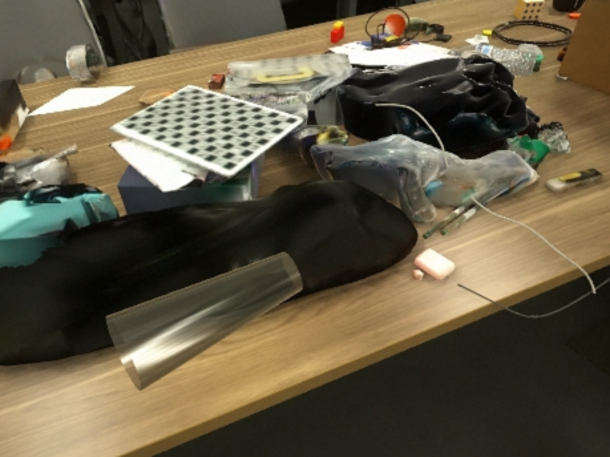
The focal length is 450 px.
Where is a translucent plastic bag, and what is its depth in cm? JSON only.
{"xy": [386, 162], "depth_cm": 75.2}
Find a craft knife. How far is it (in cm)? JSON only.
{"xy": [549, 185], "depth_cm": 79.7}
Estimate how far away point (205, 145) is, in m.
0.76
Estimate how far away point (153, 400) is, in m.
0.55
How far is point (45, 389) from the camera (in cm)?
57.5
